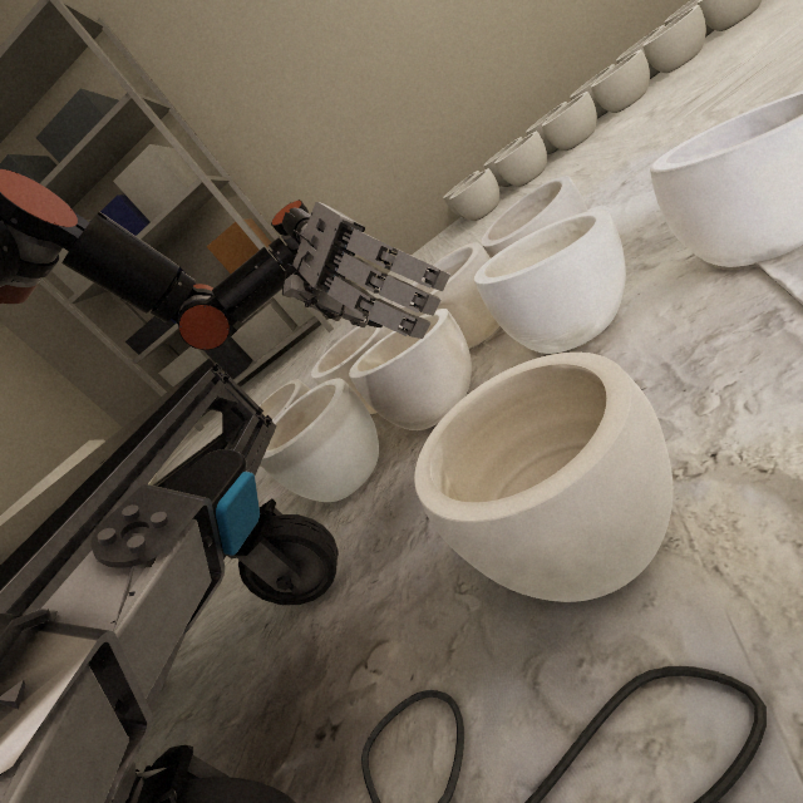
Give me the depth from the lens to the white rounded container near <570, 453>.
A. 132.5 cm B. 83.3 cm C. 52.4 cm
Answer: C
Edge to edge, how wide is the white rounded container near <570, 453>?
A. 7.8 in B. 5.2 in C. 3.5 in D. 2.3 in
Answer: A
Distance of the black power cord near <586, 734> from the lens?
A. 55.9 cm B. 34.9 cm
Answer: B
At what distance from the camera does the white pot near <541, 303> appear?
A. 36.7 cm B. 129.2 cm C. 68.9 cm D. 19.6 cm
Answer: C
